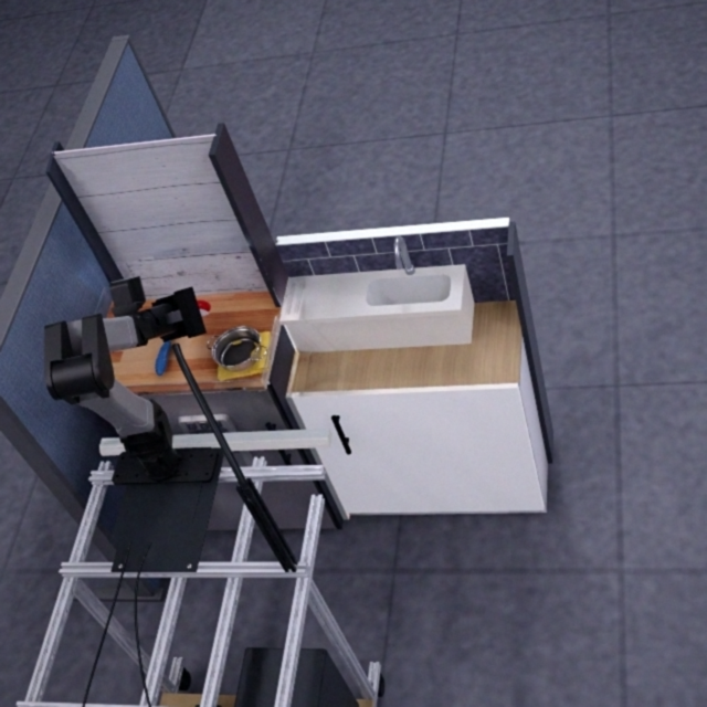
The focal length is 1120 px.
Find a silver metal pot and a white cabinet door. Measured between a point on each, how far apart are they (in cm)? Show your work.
Silver metal pot: pixel (223, 347), depth ≈ 221.5 cm
White cabinet door: pixel (391, 457), depth ≈ 239.3 cm
Gap in the image plane ≈ 41.3 cm
Depth gap = 239.3 − 221.5 = 17.8 cm
Distance = √(gap in the image plane² + depth gap²) = √(41.3² + 17.8²) = 45.0 cm
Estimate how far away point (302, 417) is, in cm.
231.5
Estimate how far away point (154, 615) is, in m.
2.587
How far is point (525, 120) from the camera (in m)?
3.374
